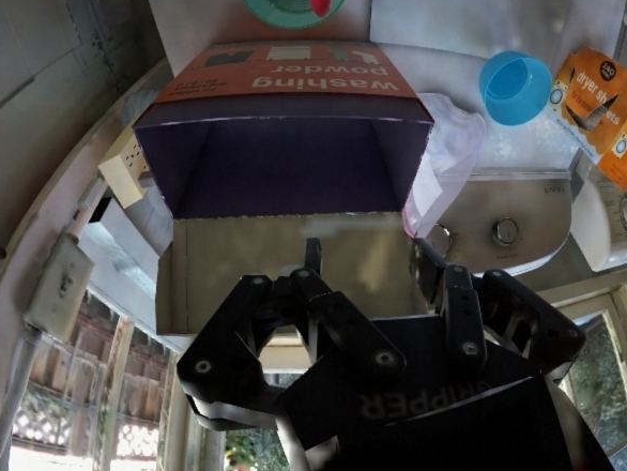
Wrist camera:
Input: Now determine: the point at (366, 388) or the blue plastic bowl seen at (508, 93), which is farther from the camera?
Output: The blue plastic bowl seen at (508, 93).
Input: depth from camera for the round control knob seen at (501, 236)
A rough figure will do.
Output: Around 45 cm.
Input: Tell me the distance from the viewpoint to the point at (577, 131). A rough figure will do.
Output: Around 29 cm.
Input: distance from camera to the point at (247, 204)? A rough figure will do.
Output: Around 28 cm.
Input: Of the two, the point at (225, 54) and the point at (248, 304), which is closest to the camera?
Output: The point at (248, 304).
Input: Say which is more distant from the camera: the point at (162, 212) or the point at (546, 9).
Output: The point at (162, 212).
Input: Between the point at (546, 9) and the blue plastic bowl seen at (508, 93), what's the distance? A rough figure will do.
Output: Around 16 cm.
